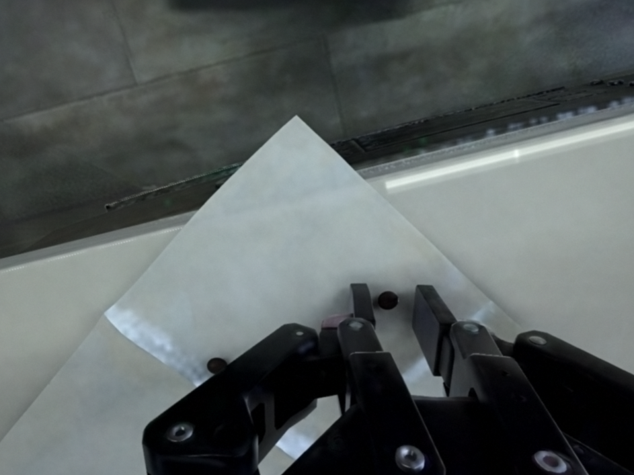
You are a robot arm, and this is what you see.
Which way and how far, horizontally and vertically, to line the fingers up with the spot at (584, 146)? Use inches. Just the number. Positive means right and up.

3.2, 2.7

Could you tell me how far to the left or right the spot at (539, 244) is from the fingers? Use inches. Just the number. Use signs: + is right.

2.7

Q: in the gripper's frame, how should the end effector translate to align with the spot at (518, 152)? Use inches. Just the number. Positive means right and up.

2.1, 2.6

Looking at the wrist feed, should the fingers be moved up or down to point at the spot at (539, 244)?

up

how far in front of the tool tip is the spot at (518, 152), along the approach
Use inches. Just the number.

0.5

